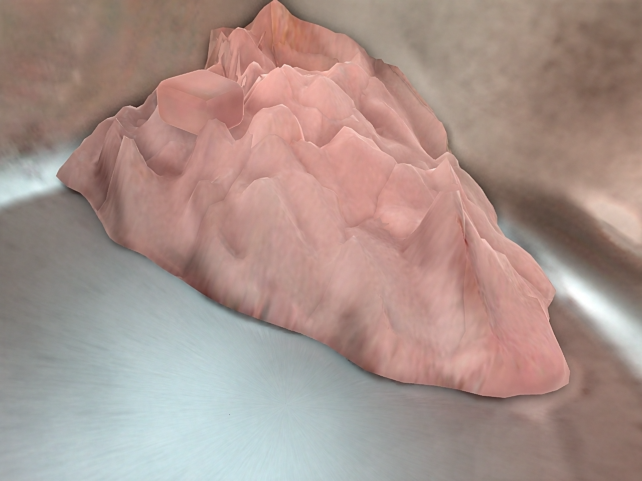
> Estimate the real-world distance between the spot at pixel (193, 250) and the pink cube seen at (177, 106). [mm]
31 mm
> Say which is nearer to the lens: the spot at pixel (56, 1) or the spot at pixel (358, 394).
The spot at pixel (358, 394)
> I'd like the distance from the camera to the spot at pixel (318, 350). [mm]
123 mm
> What's the camera's distance to the pink cube seen at (177, 106)? [mm]
133 mm
> The spot at pixel (56, 1) to the spot at pixel (288, 281), how far? [mm]
96 mm
> Is it more than 300 mm from the camera to the spot at pixel (288, 281)? Answer yes or no.
No
